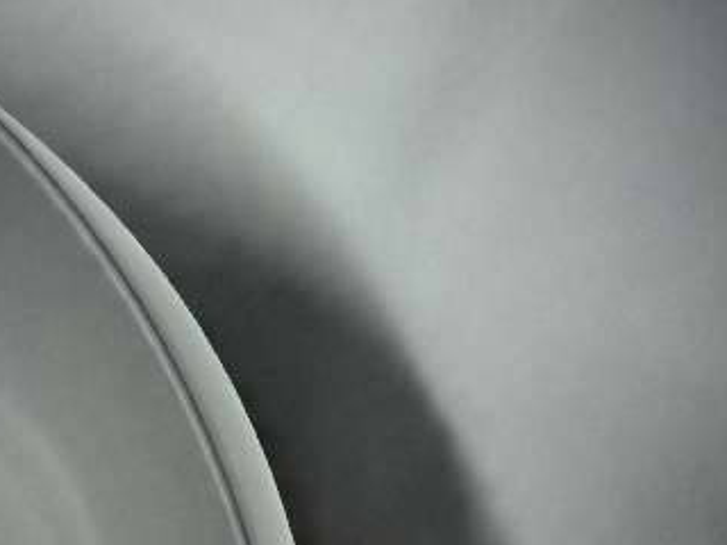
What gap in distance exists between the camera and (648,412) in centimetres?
15.8

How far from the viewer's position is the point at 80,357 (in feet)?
0.53

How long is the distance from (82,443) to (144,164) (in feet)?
0.13

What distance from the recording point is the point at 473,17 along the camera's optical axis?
0.16 metres

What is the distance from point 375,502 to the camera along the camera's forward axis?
0.537 feet

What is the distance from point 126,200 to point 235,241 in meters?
0.02

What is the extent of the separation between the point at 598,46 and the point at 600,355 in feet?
0.13

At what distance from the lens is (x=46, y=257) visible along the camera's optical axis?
0.15 metres

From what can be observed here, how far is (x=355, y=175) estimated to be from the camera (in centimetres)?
16.6

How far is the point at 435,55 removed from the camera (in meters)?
0.17

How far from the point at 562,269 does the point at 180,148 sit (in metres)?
0.05

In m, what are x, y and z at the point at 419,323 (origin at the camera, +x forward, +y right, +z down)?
(0.164, 0.007, 0.007)

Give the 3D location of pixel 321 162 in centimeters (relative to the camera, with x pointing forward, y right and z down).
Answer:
(16.7, -0.6, -1.5)

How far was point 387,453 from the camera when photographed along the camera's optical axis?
0.16 metres

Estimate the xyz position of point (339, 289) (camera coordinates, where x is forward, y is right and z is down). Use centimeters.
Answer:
(16.6, -0.3, 0.2)

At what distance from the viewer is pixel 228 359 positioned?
169 mm

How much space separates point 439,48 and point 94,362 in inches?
2.39
